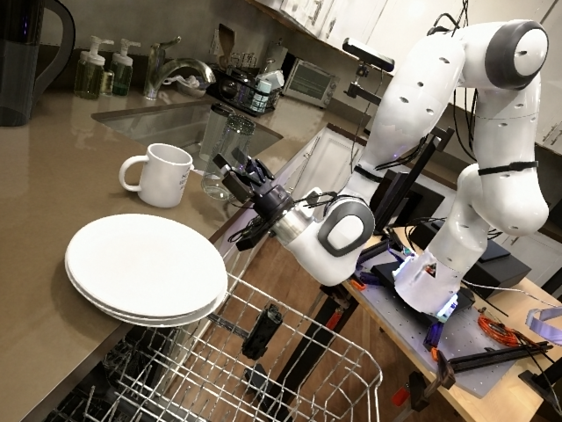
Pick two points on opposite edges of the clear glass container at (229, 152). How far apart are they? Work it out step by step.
Real span ~ 17.2 cm
Opposite edges: (215, 198), (242, 116)
Apparent span = sqrt((242 - 215)**2 + (198 - 116)**2) = 86 px
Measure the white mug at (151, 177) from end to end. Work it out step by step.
Real span ~ 11.6 cm
Opposite edges: (144, 201), (163, 144)
Apparent span = sqrt((163 - 144)**2 + (201 - 144)**2) = 60 px
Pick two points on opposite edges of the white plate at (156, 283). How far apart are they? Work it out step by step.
Real span ~ 19.8 cm
Opposite edges: (67, 249), (224, 280)
Apparent span = sqrt((224 - 67)**2 + (280 - 249)**2) = 160 px
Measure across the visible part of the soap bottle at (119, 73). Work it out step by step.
Real span ~ 16.7 cm
Opposite edges: (115, 94), (128, 40)
Apparent span = sqrt((128 - 115)**2 + (94 - 40)**2) = 56 px
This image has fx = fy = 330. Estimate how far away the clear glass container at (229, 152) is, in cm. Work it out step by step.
Distance = focal length * real span / apparent span = 330 * 17.2 / 86 = 66.0 cm
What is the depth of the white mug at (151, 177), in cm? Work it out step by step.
Distance = focal length * real span / apparent span = 330 * 11.6 / 60 = 63.8 cm
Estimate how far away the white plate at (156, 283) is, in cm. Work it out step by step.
Distance = focal length * real span / apparent span = 330 * 19.8 / 160 = 40.8 cm
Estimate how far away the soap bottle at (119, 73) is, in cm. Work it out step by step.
Distance = focal length * real span / apparent span = 330 * 16.7 / 56 = 98.4 cm
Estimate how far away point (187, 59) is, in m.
1.063
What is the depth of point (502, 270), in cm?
126.0
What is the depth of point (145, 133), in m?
1.134
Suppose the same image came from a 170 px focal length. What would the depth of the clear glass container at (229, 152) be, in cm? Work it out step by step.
Distance = focal length * real span / apparent span = 170 * 17.2 / 86 = 34.0 cm
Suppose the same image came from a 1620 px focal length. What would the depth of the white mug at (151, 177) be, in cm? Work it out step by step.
Distance = focal length * real span / apparent span = 1620 * 11.6 / 60 = 313.2 cm
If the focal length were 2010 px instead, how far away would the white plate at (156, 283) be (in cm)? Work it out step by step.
Distance = focal length * real span / apparent span = 2010 * 19.8 / 160 = 248.7 cm
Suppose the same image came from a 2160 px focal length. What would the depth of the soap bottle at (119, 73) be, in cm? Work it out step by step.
Distance = focal length * real span / apparent span = 2160 * 16.7 / 56 = 644.1 cm
